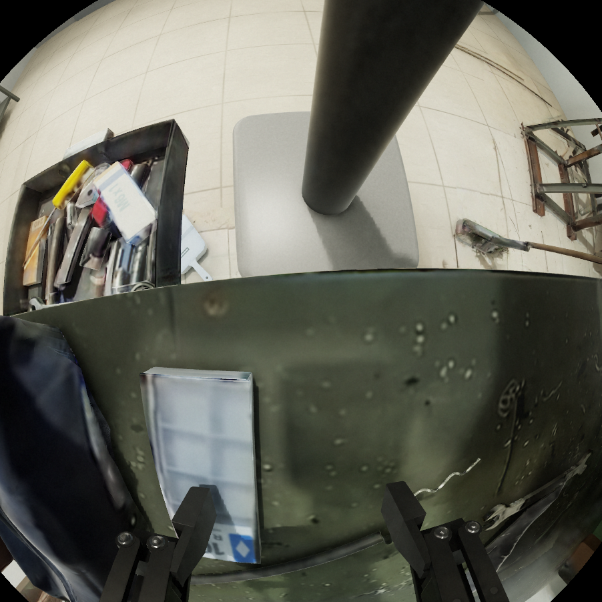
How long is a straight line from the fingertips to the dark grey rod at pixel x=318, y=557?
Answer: Around 2.1 in to the dark grey rod at pixel x=318, y=557.
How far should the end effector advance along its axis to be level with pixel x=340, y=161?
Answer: 11.6 in in the pointing direction.
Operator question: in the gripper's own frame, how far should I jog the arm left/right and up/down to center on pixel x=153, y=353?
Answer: The in-plane displacement from the gripper axis to pixel x=153, y=353 amounts to 2.1 in left and 2.1 in up.
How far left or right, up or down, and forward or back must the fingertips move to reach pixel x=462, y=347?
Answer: 2.6 in right, 2.1 in up and 0.7 in forward to reach pixel x=462, y=347.
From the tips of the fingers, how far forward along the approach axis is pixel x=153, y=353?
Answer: Approximately 0.7 in.
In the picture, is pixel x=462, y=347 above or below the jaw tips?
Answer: In the picture, pixel x=462, y=347 is above the jaw tips.
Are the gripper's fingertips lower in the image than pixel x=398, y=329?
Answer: Yes.
